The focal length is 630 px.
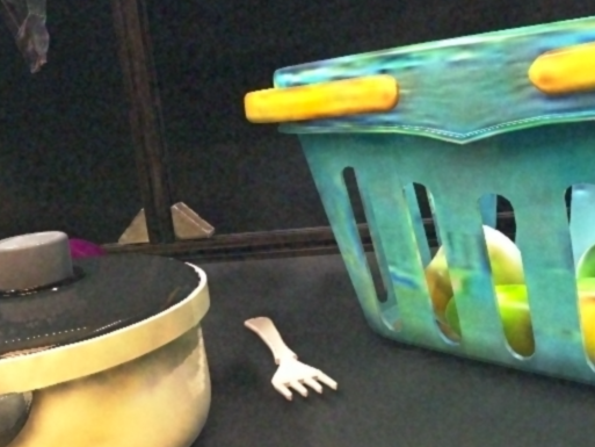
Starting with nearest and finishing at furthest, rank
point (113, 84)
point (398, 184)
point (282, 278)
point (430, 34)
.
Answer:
point (398, 184) → point (282, 278) → point (430, 34) → point (113, 84)

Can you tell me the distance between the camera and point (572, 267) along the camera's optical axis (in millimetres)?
214

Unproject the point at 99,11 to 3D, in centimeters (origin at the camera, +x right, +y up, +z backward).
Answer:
(-15.5, 16.6, -50.3)

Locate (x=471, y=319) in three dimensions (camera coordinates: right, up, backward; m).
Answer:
(0.071, -0.039, -0.255)

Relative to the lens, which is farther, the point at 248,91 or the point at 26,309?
the point at 248,91

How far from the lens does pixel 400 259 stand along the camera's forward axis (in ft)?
0.876

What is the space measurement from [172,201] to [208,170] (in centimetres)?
3.8

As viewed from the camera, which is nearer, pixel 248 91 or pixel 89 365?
pixel 89 365

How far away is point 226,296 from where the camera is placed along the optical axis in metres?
0.411

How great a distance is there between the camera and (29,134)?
1.743 feet

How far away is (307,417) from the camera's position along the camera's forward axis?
0.241 m

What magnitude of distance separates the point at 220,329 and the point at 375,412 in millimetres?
133

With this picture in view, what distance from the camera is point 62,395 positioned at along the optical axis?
0.601 ft

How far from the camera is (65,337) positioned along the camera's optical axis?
0.594ft

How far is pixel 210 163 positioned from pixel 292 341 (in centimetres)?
23.4

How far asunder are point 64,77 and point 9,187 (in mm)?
106

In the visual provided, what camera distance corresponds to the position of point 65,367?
0.584 feet
